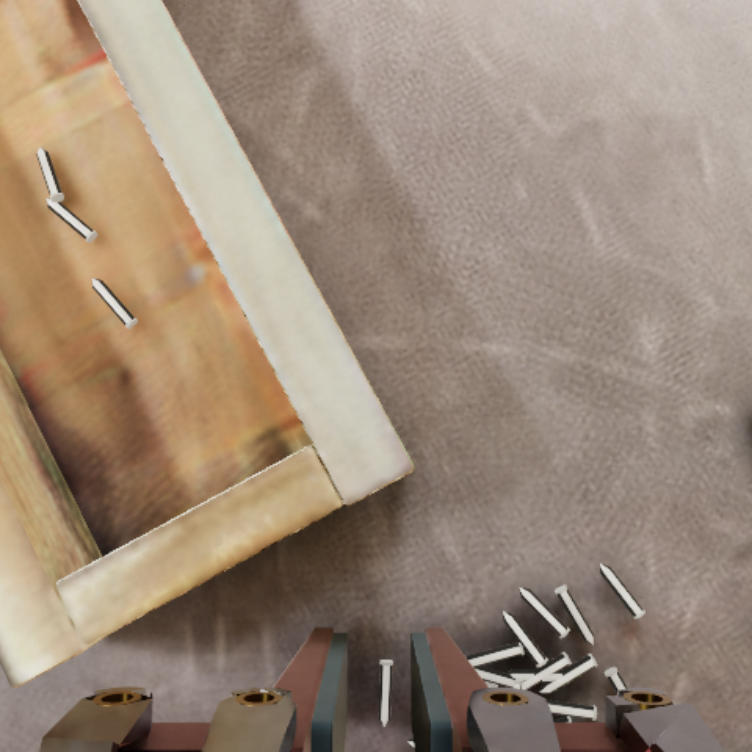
Tell me how to nudge the arm so it's aiming right at point (x=561, y=430). Measure in metres.
right by 0.043; up by 0.054
Going by the picture from the wrist, should the gripper shift up or shift down to point at point (x=522, y=332)?
up
Please say if point (x=522, y=332) is on the left or right of the tool.
right
